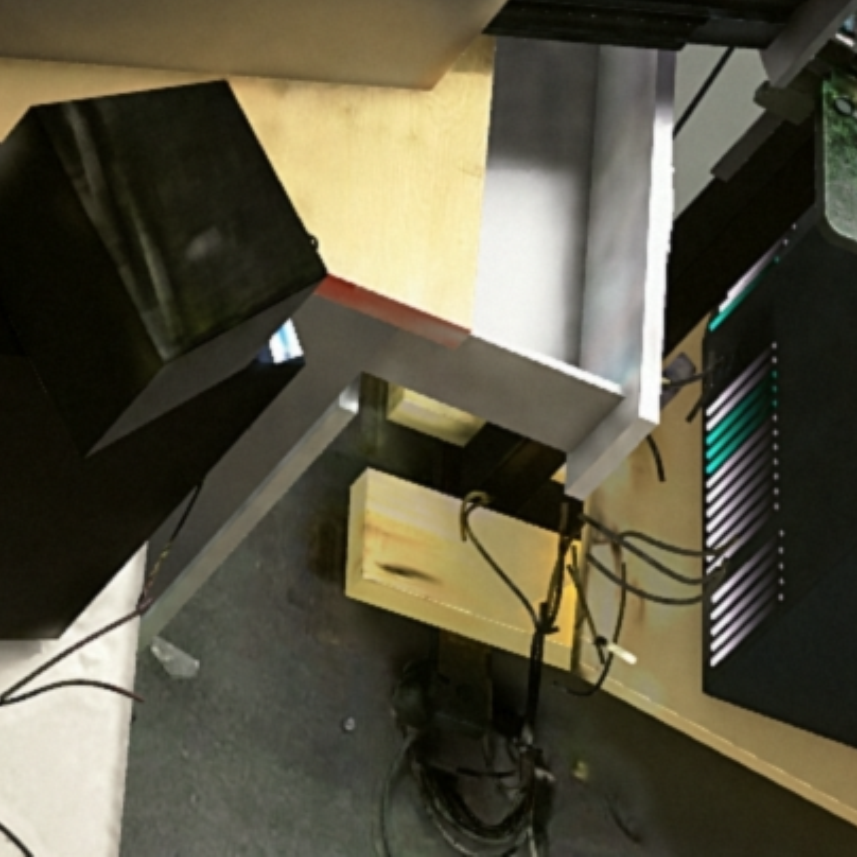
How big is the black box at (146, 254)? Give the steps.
Real size ≈ 23.0 cm
Edge pixels: (65, 102), (214, 383)
Apparent size = √((214 - 65)² + (383 - 102)²) = 318 px
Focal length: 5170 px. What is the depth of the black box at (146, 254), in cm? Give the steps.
Distance = focal length · real size / apparent size = 5170 · 23.0 / 318 = 373.9 cm
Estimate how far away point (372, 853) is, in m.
5.064
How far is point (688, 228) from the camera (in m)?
5.051
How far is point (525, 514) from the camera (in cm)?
544.1
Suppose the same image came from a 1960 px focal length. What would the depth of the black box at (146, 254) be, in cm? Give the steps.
Distance = focal length · real size / apparent size = 1960 · 23.0 / 318 = 141.8 cm
